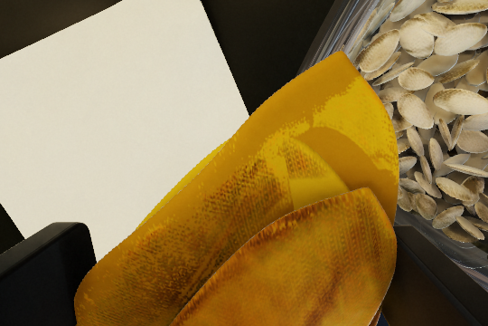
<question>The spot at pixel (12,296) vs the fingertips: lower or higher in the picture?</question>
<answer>lower</answer>
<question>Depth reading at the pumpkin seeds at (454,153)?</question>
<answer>approximately 14.0 cm</answer>
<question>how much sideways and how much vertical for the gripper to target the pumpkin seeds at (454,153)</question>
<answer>right: 10.3 cm; up: 1.1 cm</answer>
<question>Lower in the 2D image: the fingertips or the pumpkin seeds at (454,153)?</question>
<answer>the fingertips</answer>
